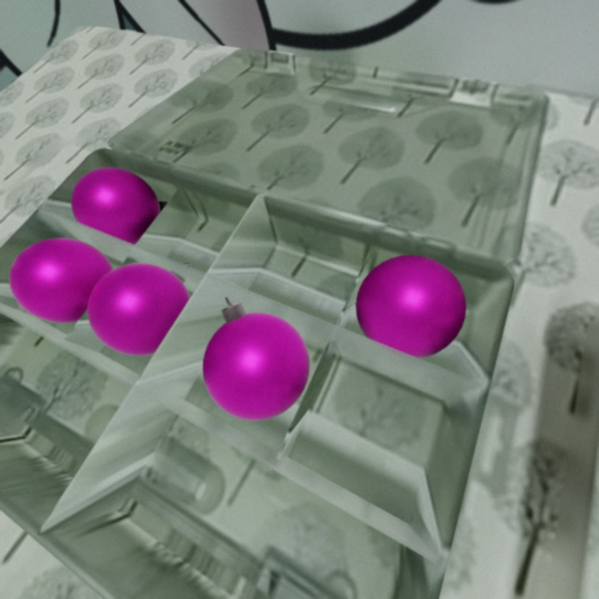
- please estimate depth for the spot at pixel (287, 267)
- 22.0 cm
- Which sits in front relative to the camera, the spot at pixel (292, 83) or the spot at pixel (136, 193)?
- the spot at pixel (136, 193)
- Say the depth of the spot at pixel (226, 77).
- 31.6 cm
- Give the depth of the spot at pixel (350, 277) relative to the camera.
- 21.1 cm
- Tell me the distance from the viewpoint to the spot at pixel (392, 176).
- 21.7 cm
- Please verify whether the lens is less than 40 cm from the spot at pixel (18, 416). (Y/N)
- Y
